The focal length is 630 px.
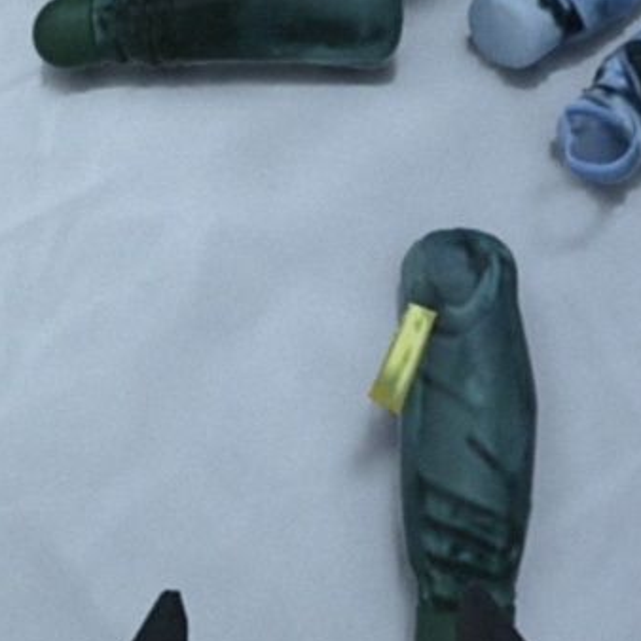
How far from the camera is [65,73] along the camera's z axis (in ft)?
0.95

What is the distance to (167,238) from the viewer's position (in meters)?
0.27

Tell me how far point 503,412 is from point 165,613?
14.7cm

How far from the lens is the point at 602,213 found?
30.2 centimetres

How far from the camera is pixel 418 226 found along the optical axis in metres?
0.28

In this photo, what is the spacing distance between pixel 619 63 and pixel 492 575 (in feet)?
0.85

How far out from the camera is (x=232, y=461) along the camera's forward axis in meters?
0.24

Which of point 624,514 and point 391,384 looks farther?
point 624,514

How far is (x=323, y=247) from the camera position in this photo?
275mm

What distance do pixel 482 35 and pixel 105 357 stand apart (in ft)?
0.82

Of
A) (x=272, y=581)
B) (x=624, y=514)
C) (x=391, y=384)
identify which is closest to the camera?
(x=391, y=384)

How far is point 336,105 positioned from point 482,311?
136 mm

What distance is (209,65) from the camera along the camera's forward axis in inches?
11.78

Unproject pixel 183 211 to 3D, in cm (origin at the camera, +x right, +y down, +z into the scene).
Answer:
(-6.1, -4.9, 27.3)

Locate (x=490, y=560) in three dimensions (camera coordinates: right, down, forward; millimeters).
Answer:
(60, 81, 200)

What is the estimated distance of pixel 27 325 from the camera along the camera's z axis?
25.0 cm

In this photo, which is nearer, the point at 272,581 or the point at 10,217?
the point at 272,581
